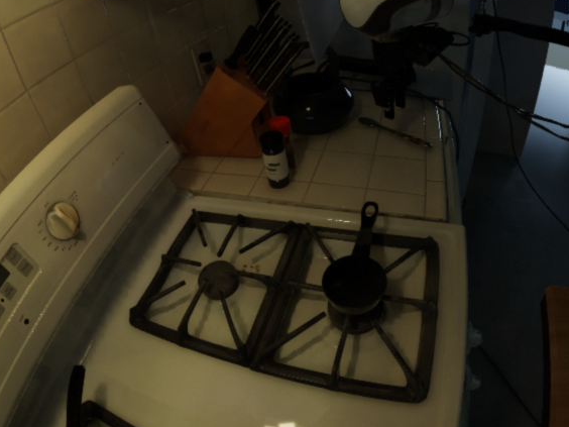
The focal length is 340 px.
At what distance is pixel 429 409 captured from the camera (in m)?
0.33

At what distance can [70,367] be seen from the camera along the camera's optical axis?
0.43 m

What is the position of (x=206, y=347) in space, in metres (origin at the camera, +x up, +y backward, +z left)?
(-0.190, -0.442, 0.112)

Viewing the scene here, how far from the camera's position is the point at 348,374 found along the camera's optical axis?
0.41 metres

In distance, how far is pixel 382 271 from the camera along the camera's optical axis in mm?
427

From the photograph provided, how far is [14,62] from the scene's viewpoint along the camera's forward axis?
1.172ft

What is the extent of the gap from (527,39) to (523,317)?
157.1cm

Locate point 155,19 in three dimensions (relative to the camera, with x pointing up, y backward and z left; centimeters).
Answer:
(43.4, -63.1, 29.4)

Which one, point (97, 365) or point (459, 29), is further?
point (459, 29)

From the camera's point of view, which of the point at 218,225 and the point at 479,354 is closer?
the point at 218,225

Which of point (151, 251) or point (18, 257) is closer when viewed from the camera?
point (18, 257)

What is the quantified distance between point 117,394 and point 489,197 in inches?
80.54

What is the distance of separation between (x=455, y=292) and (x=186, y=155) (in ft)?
2.17

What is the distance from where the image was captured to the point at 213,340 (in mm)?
485

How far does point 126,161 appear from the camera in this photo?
0.50 meters

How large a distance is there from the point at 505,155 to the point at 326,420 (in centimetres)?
235.2

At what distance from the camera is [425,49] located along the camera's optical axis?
1.545 ft

